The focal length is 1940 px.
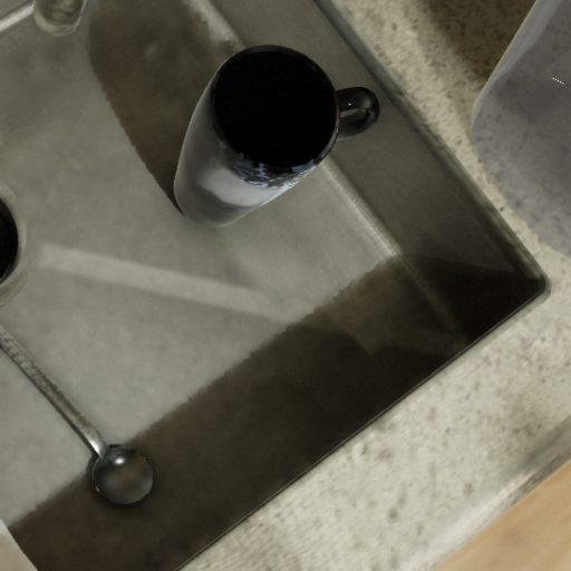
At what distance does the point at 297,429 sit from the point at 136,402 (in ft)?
0.380

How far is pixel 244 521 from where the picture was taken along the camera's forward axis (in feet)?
3.833

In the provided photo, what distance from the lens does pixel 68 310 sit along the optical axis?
134.1 cm

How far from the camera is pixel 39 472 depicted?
1300 millimetres

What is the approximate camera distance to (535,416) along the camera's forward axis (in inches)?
49.03

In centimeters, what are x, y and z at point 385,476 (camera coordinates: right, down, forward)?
(6.2, 11.9, 120.3)

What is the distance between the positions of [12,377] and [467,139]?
1.137 ft

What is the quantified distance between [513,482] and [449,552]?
0.063 m

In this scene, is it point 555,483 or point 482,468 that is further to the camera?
point 555,483

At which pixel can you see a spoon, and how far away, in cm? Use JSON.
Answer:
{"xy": [123, 484], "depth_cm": 131.1}

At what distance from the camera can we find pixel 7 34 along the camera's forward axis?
4.546 ft

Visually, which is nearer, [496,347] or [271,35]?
[496,347]

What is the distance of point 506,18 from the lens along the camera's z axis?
1.333m

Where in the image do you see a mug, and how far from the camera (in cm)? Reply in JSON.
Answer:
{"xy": [268, 107], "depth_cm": 132.3}

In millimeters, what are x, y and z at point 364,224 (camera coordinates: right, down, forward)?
(58, -45, 1422)

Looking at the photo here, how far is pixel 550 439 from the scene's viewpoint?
4.079ft

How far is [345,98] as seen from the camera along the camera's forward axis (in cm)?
127.9

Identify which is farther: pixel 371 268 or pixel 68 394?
pixel 371 268

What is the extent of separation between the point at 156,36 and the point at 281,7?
11.0 cm
